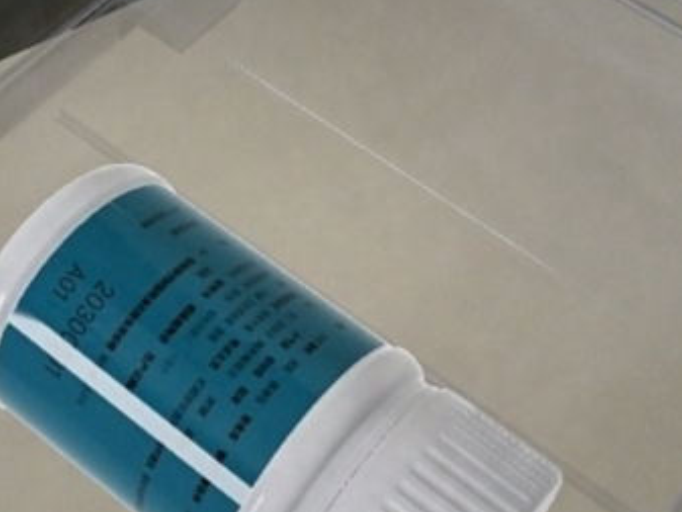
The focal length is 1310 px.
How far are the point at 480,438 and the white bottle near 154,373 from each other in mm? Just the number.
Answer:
39
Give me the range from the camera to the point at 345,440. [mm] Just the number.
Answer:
149
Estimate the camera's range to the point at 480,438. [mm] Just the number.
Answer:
153
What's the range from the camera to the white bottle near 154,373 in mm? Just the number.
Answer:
153
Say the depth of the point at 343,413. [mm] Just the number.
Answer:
149
